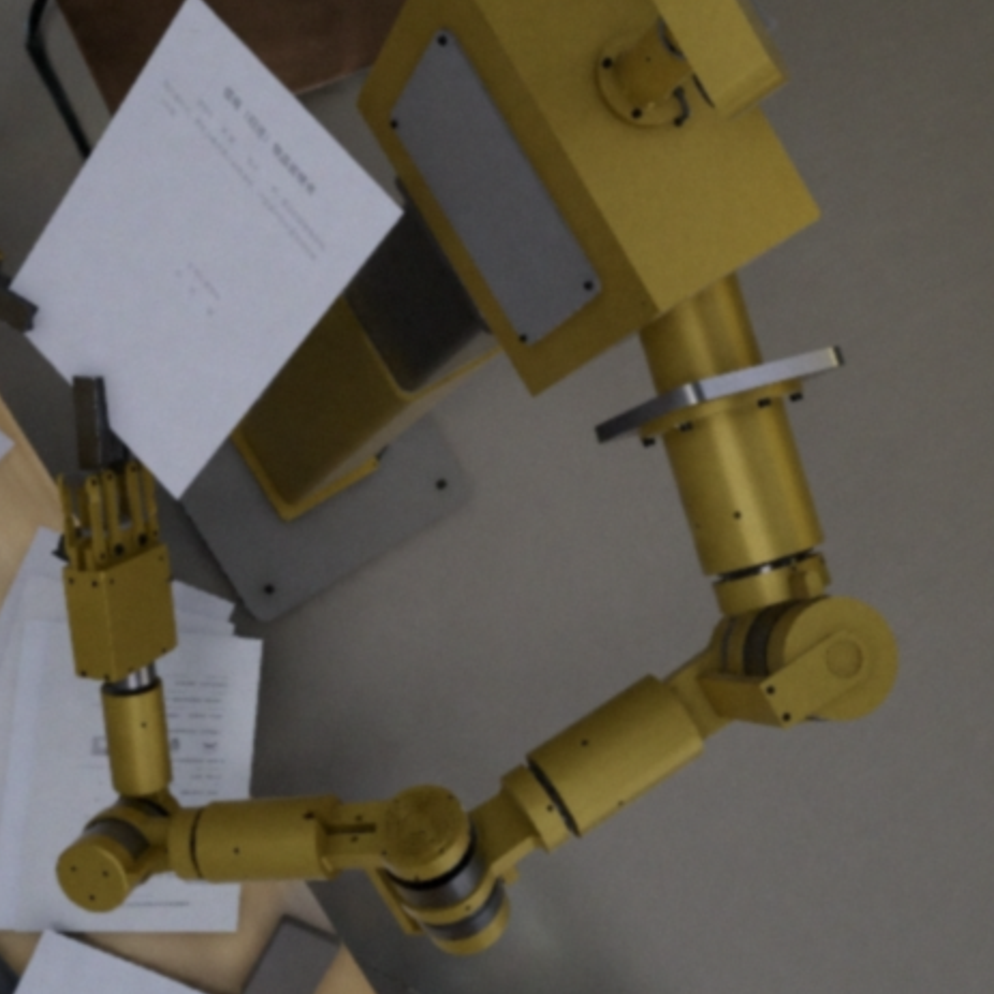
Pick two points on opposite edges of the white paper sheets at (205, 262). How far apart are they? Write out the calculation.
Actual size ≈ 21.2 cm
Opposite edges: (83, 166), (302, 338)
Size in pixels = √((302 − 83)² + (338 − 166)²) = 278 px
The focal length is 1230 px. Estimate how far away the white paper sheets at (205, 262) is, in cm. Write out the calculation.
Depth = focal length × actual size / size in pixels = 1230 × 21.2 / 278 = 93.8 cm
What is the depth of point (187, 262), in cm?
88.9
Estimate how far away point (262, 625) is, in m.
2.04
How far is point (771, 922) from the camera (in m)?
2.29
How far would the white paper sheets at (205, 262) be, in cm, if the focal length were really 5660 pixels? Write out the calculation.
Depth = focal length × actual size / size in pixels = 5660 × 21.2 / 278 = 431.6 cm
